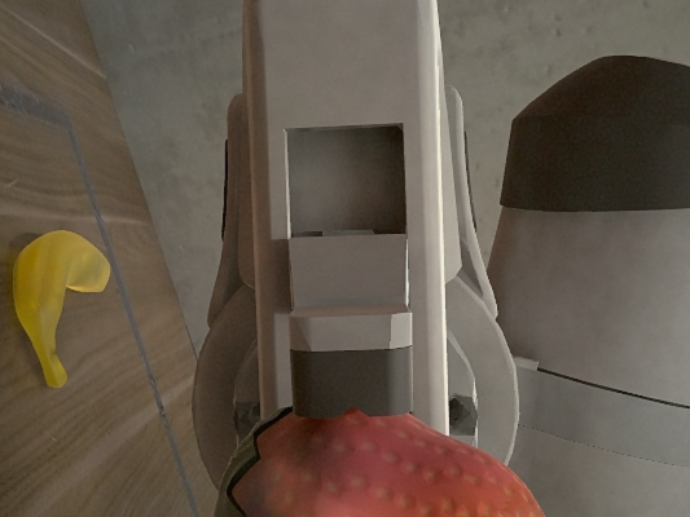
[INFO] less depth (the yellow banana at 45,292 vs the spot at 247,273): The spot at 247,273
[INFO] less depth (the spot at 209,376 vs the spot at 302,96): The spot at 302,96
[INFO] less depth (the spot at 452,286 vs the spot at 152,487): The spot at 452,286
[INFO] less depth (the spot at 467,120 vs the spot at 373,446): The spot at 373,446
[INFO] estimated 3D distance, the yellow banana at 45,292 to the spot at 452,286: 0.379 meters
